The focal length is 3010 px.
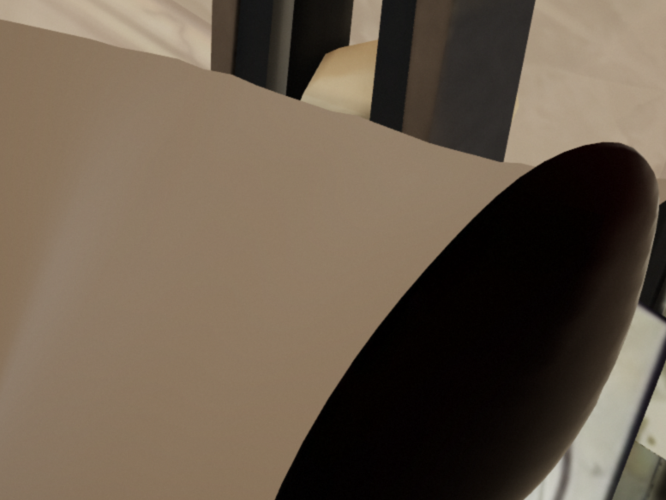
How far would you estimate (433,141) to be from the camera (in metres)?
0.48

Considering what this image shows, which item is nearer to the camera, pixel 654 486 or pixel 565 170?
pixel 565 170

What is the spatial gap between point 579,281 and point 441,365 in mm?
21

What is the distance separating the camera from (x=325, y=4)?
51.2 cm

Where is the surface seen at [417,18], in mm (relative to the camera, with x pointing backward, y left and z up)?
(-475, -13, 37)

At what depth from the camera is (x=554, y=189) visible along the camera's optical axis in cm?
36.3

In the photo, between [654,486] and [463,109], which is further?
[654,486]

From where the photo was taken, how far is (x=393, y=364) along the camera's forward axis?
1.235 ft

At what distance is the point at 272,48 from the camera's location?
50.4cm

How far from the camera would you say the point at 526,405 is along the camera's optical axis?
0.39 meters

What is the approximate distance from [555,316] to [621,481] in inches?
25.64

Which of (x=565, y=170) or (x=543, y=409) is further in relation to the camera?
(x=543, y=409)

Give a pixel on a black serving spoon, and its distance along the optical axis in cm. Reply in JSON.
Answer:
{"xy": [498, 376], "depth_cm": 38.0}

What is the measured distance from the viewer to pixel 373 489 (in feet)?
1.28

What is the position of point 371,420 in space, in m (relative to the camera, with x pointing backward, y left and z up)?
(-0.382, -0.005, -0.022)

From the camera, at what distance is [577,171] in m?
0.36

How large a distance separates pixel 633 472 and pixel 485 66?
55.4 centimetres
